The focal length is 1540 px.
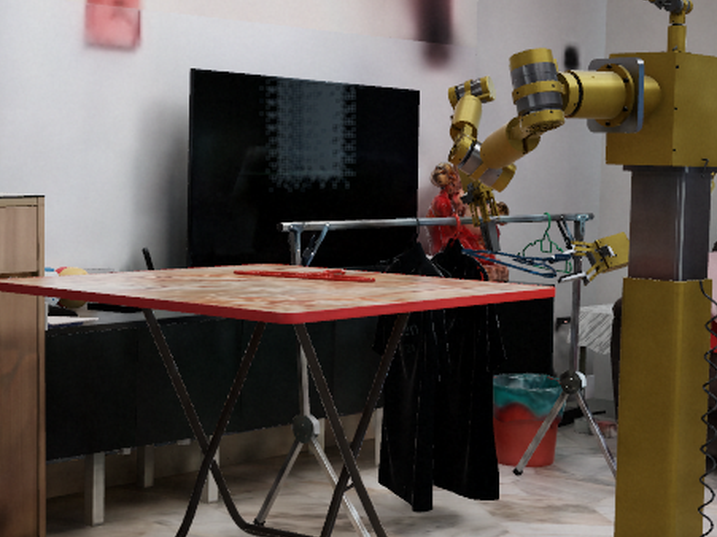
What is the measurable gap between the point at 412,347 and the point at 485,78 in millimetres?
835

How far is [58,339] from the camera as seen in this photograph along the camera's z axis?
3875 millimetres

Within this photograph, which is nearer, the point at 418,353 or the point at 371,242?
the point at 418,353

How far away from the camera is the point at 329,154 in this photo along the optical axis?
4.998 metres

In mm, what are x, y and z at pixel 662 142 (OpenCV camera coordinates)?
(670, -279, 3400)

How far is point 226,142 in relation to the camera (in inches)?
182.33

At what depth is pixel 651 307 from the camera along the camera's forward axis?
3517 millimetres

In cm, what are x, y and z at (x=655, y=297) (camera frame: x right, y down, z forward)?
(67.7, 6.7, 350.8)

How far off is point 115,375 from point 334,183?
127.4 cm

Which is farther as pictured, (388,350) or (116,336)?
(116,336)

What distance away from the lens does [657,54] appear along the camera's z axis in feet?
11.151

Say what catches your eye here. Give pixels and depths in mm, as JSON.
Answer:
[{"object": "blue hanger", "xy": [558, 259], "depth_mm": 3785}, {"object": "metal clothes rack", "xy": [569, 386], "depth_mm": 4740}]

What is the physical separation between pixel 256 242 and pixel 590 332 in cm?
166.8

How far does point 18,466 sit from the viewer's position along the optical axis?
358.6 centimetres

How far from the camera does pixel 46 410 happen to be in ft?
12.694

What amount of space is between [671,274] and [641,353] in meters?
0.198

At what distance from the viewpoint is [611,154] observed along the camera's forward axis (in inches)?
137.25

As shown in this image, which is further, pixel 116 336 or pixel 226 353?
pixel 226 353
